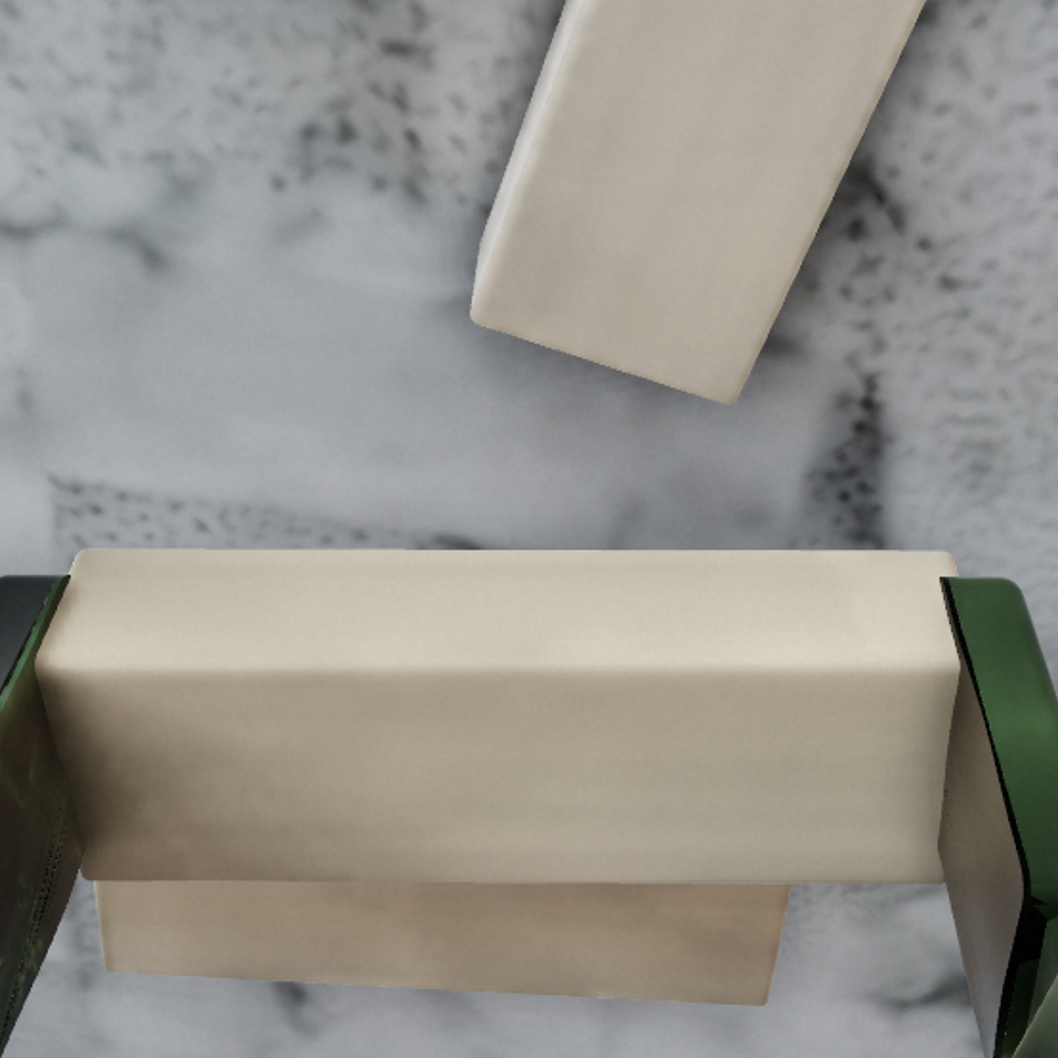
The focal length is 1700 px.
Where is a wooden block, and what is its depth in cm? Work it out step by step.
Location: (612, 734)
Endpoints: (48, 715), (950, 717)
Size in the image = √((950 - 48)² + (717 - 715)²) = 902 px
Real size ≈ 7.2 cm
Distance = focal length × real size / size in the image = 1700 × 7.2 / 902 = 13.6 cm
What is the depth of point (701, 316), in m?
0.145
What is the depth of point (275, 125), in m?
0.152
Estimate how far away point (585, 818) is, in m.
0.142
